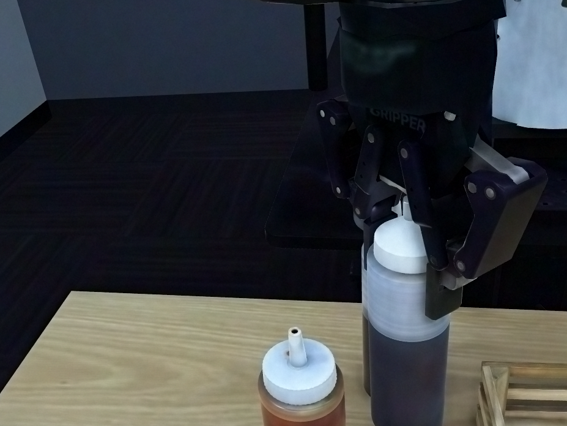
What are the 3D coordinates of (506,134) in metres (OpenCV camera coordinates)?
(0.238, -0.084, 0.673)

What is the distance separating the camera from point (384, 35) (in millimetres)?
259

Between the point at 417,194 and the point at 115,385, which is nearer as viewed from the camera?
the point at 417,194

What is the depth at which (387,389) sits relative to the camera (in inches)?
15.21

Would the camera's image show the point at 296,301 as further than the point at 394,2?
Yes

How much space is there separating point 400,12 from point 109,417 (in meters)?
0.41

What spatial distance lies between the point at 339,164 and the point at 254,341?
26.4 centimetres

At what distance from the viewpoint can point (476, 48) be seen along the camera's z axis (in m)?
0.26

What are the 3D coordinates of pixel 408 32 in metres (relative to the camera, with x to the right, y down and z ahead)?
(0.051, -0.074, 0.255)

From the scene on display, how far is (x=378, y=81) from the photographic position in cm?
27.2

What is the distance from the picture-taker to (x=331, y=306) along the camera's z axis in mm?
609

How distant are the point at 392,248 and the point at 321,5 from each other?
0.68 meters

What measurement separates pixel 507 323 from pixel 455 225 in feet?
0.98

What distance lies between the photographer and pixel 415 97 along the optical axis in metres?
0.27

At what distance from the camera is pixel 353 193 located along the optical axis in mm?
368

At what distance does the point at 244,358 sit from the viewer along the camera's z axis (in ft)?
1.82

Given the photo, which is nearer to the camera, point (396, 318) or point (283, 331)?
point (396, 318)
